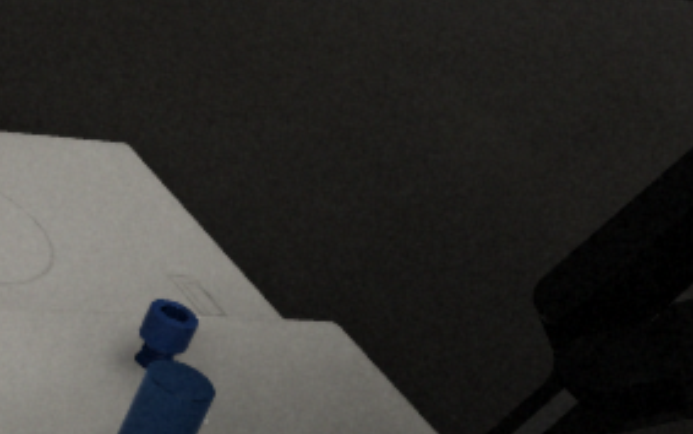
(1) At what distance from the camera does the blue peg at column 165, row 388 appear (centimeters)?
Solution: The blue peg at column 165, row 388 has a depth from the camera of 62.1 cm.
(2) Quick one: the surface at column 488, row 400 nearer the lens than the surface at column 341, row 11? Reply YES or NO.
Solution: YES.
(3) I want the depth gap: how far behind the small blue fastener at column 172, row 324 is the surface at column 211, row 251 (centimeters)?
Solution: The depth gap between the small blue fastener at column 172, row 324 and the farther surface at column 211, row 251 is 11.4 cm.
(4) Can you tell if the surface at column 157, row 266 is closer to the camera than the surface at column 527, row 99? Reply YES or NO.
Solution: YES.
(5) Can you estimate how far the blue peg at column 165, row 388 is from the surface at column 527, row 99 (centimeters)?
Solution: Between the surface at column 527, row 99 and the blue peg at column 165, row 388, the distance is 45.0 cm.
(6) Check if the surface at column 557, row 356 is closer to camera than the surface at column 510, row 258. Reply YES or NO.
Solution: YES.
